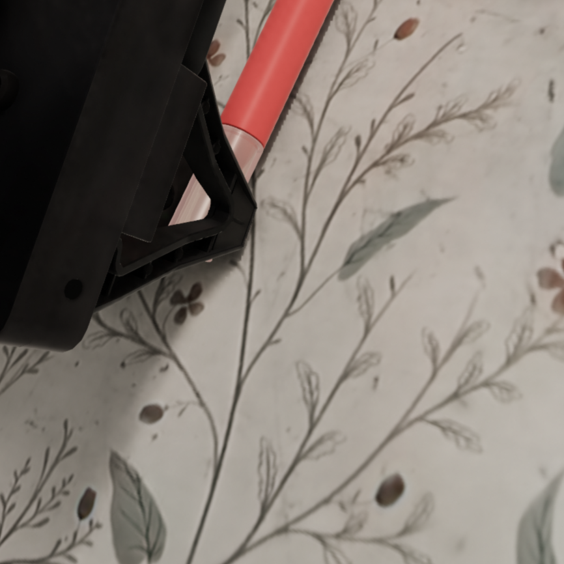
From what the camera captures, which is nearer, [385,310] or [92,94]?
[92,94]

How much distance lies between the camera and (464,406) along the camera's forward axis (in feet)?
0.530

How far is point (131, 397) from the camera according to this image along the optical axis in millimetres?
203

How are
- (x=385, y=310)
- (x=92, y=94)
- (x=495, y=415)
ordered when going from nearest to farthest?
(x=92, y=94) < (x=495, y=415) < (x=385, y=310)

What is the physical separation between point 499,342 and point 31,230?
4.41 inches

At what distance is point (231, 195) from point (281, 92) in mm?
36

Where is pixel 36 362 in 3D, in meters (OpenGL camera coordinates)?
(-0.078, -0.026, -0.224)

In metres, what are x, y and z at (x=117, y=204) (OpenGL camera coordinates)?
(-0.023, 0.011, -0.098)

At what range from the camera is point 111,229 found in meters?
0.099

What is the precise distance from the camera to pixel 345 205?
19.4 centimetres

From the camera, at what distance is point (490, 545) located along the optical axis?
5.87 inches

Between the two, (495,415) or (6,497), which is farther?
(6,497)

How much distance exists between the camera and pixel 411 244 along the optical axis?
18.2 cm

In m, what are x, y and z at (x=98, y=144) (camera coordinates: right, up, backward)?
(-0.024, 0.018, -0.092)

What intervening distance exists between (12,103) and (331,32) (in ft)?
0.471

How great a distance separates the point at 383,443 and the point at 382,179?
71mm

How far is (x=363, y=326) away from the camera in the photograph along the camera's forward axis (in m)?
0.179

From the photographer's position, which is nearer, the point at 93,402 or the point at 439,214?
the point at 439,214

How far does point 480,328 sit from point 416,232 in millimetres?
31

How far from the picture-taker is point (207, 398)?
7.55 inches

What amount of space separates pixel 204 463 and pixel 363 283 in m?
0.063

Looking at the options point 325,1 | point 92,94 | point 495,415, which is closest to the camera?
point 92,94

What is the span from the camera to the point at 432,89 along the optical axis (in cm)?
19.5
